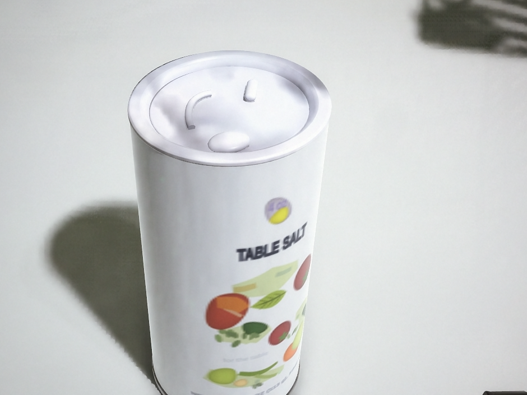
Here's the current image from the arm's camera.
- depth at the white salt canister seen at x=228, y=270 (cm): 16.2
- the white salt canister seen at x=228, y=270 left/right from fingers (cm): 0.8 right
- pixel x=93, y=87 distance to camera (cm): 32.4
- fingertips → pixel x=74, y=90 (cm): 21.6
